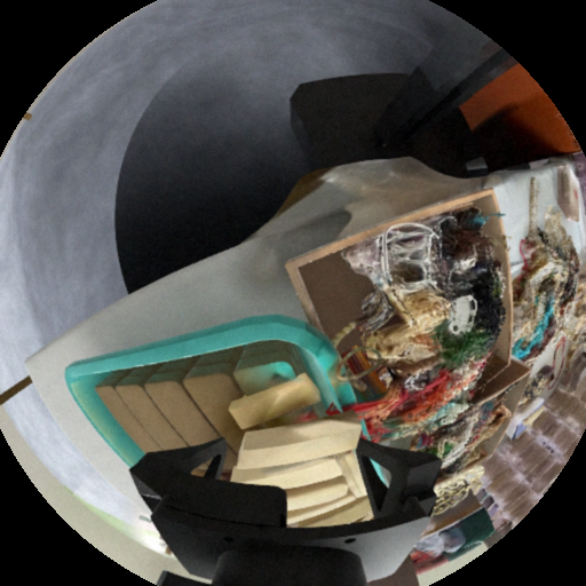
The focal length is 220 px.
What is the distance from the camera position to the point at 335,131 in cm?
59.5

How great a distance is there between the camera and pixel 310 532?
41mm

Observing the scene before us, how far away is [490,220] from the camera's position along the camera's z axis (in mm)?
156

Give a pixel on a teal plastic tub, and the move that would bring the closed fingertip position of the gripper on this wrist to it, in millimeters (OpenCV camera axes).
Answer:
(322, 353), offset (20, -77, 3)

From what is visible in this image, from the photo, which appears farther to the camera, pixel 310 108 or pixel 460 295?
pixel 310 108

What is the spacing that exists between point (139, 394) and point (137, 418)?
45 millimetres

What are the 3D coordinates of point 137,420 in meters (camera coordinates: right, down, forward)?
(-0.183, 0.151, 0.187)

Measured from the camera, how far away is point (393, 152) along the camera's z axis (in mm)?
607

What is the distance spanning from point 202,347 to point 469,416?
0.319m

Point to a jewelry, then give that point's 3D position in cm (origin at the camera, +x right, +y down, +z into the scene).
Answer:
(450, 341), at (12.2, 3.8, 14.0)

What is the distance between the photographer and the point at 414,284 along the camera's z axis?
0.476ft

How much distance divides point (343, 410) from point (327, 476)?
65 mm

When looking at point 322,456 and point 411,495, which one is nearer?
point 411,495

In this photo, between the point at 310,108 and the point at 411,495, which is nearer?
the point at 411,495

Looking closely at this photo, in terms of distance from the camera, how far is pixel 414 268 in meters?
0.148

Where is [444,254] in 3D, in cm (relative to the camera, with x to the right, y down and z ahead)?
(12.7, -3.2, 15.4)

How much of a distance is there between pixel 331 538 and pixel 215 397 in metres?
0.156

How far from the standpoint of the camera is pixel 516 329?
0.206m

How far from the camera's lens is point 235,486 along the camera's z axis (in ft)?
0.208

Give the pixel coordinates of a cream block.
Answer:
(316, 443)
